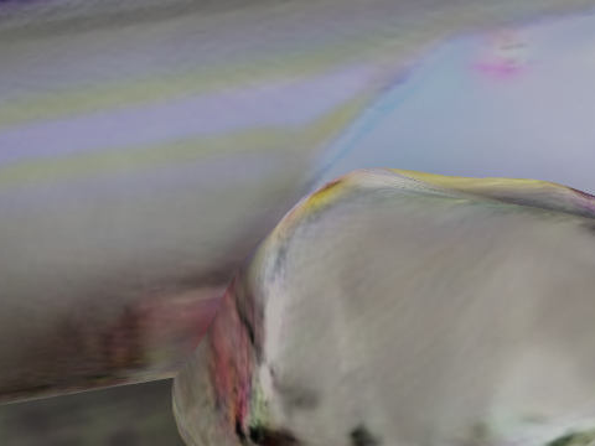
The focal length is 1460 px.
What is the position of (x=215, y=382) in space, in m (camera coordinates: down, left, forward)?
(0.034, 0.017, 0.306)

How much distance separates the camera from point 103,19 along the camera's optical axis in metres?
0.305

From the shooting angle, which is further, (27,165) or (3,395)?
(3,395)

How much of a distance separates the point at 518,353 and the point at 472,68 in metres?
0.072

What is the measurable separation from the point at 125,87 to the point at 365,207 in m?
0.064

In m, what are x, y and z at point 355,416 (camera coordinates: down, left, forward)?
(0.036, -0.011, 0.267)

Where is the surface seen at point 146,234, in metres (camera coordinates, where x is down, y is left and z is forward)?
(0.002, 0.031, 0.297)

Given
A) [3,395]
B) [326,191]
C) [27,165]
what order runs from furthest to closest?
[3,395] > [27,165] > [326,191]

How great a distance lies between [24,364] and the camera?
31.0cm

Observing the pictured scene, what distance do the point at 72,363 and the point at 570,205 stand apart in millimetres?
117

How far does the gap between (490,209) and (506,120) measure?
0.167 feet

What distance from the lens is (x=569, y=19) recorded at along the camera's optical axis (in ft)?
1.001

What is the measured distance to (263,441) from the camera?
282 millimetres

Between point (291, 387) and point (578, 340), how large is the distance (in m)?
0.055

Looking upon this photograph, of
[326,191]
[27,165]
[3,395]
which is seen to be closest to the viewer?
[326,191]

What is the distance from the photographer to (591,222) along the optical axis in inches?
10.03

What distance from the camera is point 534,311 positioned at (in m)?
0.253

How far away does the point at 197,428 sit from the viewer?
1.032 feet

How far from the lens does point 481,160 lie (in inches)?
11.88

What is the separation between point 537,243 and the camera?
0.828 feet

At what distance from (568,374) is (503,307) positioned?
17mm

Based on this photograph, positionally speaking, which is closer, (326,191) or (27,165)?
(326,191)
